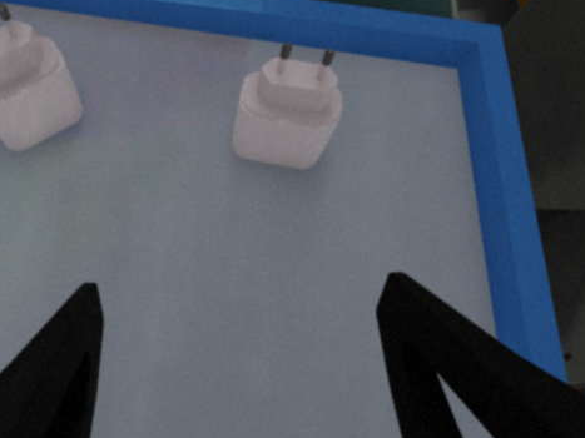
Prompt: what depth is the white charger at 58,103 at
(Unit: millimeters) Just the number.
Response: 230

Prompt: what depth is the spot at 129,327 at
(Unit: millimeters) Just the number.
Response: 226

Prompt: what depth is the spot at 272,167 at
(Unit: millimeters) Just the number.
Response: 271

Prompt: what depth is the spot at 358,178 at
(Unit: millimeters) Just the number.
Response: 279

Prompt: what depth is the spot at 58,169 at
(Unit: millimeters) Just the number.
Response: 244

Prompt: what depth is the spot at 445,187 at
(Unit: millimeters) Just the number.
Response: 288

